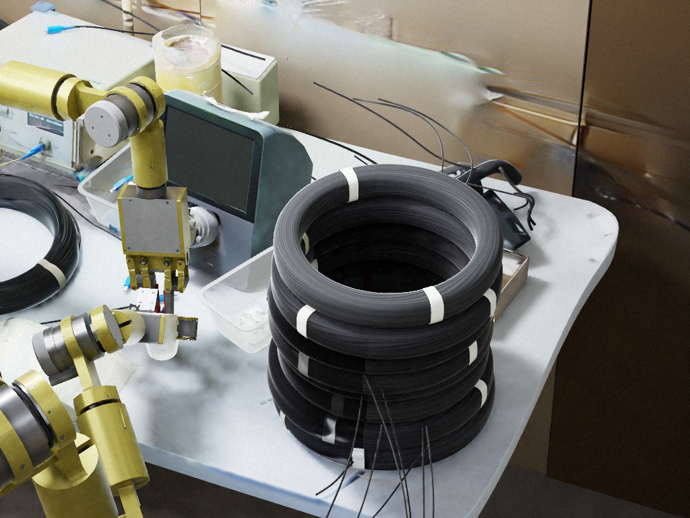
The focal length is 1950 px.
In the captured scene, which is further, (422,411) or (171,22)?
(171,22)

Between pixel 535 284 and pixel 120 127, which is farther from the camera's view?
pixel 535 284

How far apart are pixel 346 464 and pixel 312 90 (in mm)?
853

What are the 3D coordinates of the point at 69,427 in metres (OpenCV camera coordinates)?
(-0.305, 0.187, 2.151)

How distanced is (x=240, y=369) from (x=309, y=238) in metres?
0.317

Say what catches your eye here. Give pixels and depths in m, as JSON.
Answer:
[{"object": "black cable coil", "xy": [22, 189], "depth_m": 3.138}]

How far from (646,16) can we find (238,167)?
0.668m

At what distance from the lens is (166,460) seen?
9.081 feet

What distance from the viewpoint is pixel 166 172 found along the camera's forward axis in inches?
107.38

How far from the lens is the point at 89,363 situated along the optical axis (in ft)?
8.258

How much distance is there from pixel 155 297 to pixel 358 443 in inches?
14.15

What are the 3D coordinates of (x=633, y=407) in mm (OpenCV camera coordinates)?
(519, 266, 3499)

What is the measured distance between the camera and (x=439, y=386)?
2636 mm

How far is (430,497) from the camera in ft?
8.812

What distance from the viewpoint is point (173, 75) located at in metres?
3.074

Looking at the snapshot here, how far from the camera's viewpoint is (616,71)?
3072mm

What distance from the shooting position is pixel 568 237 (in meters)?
3.111

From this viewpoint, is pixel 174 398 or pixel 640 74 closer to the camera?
pixel 174 398
